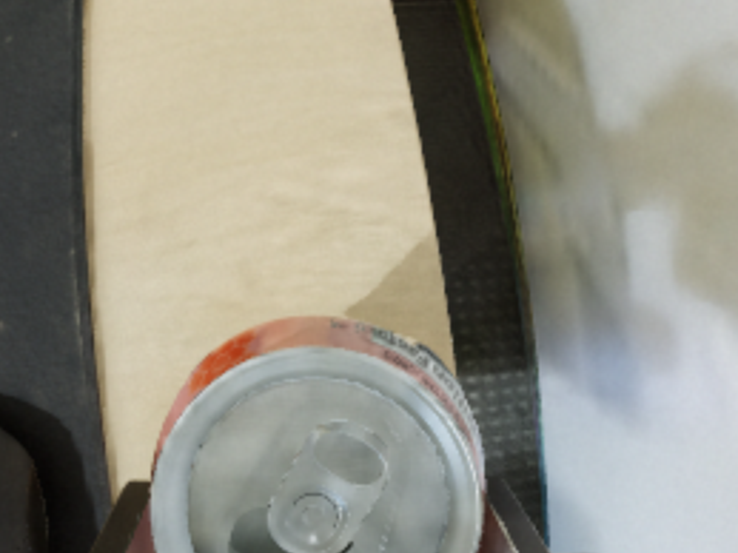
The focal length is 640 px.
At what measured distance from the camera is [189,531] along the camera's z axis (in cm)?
9.7

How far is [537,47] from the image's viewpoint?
2.739 feet

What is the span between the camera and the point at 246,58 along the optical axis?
235 millimetres

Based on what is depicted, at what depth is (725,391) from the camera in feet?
1.746

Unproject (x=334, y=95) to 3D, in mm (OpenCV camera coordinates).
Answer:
(-12, -69, 237)

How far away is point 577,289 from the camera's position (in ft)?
2.743

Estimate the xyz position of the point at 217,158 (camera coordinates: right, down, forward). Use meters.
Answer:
(-0.054, -0.044, 0.229)

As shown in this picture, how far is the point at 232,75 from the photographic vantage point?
0.233 meters

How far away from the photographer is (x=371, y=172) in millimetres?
235

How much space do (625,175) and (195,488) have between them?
2.215 ft

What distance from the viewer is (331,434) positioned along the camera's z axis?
3.95 inches

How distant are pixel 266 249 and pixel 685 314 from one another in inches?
20.09

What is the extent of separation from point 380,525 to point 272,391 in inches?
1.11

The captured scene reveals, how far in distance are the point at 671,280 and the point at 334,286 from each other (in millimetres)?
502

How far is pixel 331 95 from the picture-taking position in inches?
9.33

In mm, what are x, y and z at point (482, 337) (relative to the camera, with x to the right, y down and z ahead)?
(187, 97, 1033)

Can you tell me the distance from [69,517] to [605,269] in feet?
2.246
